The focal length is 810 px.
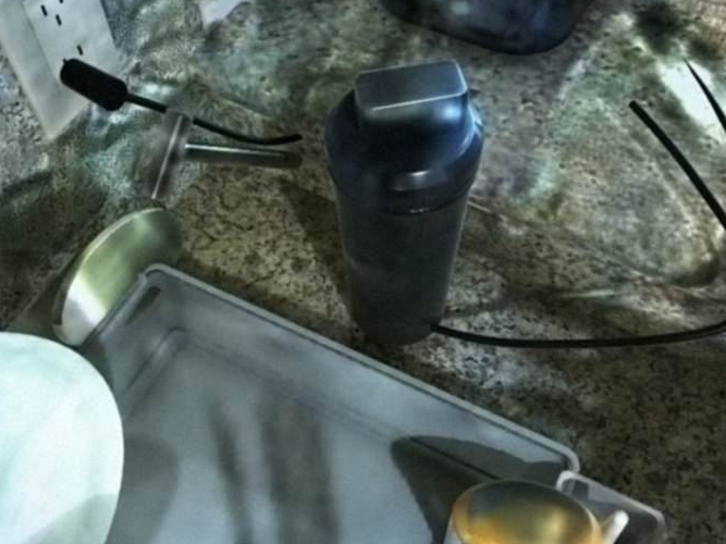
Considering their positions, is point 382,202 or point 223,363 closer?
point 382,202

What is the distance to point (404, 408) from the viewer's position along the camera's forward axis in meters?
0.50

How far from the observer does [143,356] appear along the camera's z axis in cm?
55.1

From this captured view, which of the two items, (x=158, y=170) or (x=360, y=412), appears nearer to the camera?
(x=158, y=170)

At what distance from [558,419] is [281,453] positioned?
0.631 ft

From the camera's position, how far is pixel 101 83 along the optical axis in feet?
1.55

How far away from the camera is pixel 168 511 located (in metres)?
0.51

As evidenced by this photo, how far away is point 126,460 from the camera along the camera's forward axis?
533 millimetres

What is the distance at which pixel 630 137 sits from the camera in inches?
21.80

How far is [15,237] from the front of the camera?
0.52 meters

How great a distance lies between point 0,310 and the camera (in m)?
0.54

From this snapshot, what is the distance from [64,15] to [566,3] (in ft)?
1.10

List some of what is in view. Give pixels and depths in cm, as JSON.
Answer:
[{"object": "black bottle", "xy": [405, 201], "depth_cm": 43.5}]

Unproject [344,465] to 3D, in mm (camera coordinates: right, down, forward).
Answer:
(-12, 125, 528)

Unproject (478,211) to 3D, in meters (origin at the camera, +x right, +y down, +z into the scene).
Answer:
(0.083, -0.043, 0.584)

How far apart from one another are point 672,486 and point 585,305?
141 mm

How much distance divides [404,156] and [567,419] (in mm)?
243

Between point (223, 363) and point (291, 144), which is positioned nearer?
point (223, 363)
